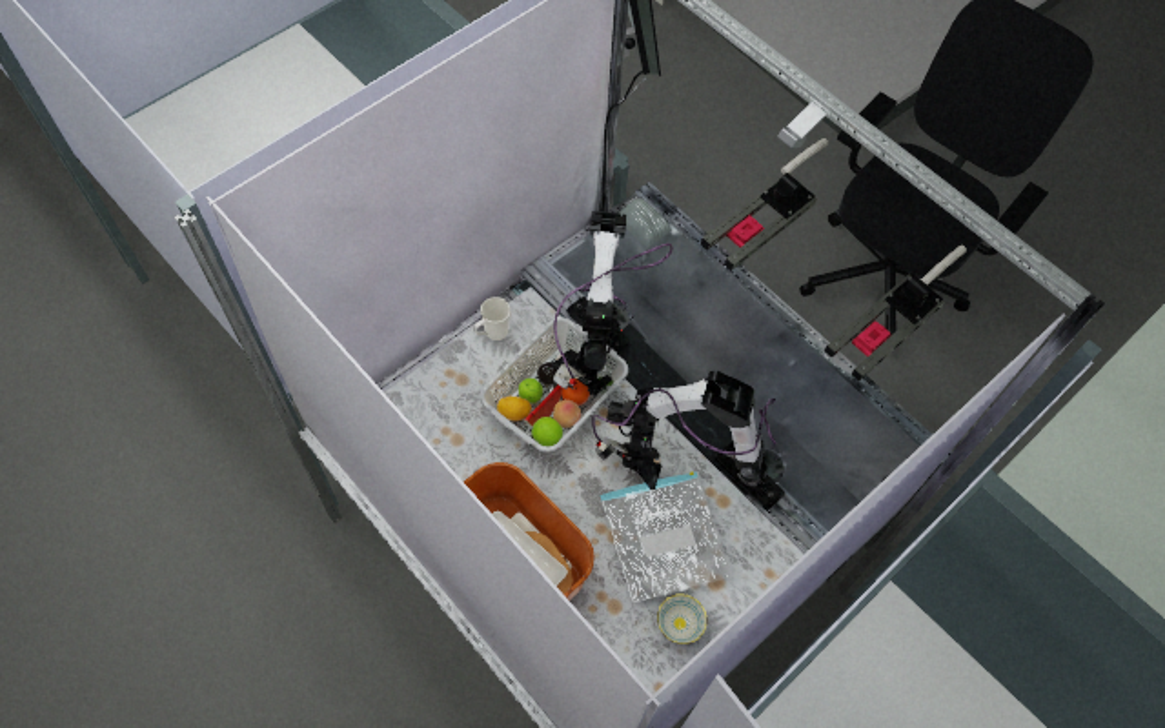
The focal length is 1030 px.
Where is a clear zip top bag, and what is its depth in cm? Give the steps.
Pixel: (674, 554)
Edges: (652, 489), (683, 591)
Size in the image = sqrt((683 - 652)^2 + (591 - 489)^2) = 107 px
Real size ≈ 27.6 cm
Distance = focal length * real size / size in the image = 1030 * 27.6 / 107 = 265.7 cm
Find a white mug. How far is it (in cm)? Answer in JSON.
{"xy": [492, 315], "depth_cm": 291.9}
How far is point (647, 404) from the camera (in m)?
2.518
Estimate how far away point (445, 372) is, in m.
2.867
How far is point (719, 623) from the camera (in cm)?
255.4
